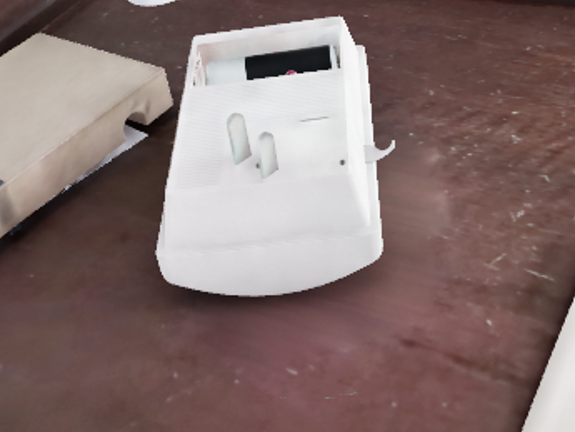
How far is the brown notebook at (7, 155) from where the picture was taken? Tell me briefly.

The depth is 415 mm.

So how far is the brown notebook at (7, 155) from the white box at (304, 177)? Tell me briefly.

Around 134 mm, point to point.

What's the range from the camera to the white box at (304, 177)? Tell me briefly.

Around 342 mm.

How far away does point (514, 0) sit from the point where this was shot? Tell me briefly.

Somewhere near 490 mm.

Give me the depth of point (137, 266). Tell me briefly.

Roughly 386 mm from the viewpoint.

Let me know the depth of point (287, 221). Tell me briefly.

Point (287, 221) sits about 348 mm away.

